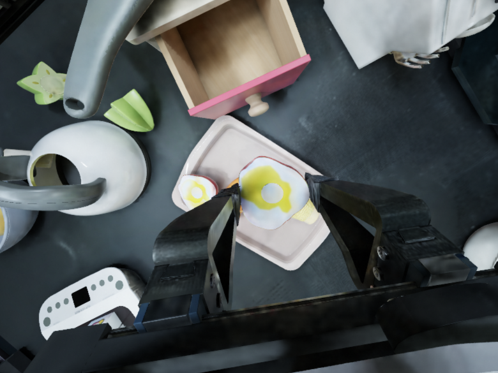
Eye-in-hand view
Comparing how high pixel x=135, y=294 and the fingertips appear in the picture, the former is lower.
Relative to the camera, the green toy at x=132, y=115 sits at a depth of 23.2 cm.
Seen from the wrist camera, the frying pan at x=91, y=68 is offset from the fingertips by 10.9 cm left.
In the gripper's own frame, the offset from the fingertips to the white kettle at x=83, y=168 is 19.2 cm left, 1.7 cm down and 7.4 cm forward.
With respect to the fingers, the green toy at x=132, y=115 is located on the left.
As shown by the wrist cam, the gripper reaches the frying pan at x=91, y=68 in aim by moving up.
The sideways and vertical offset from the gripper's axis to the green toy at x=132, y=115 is 15.1 cm left and 2.8 cm up.
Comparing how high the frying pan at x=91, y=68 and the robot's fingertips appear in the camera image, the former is higher.
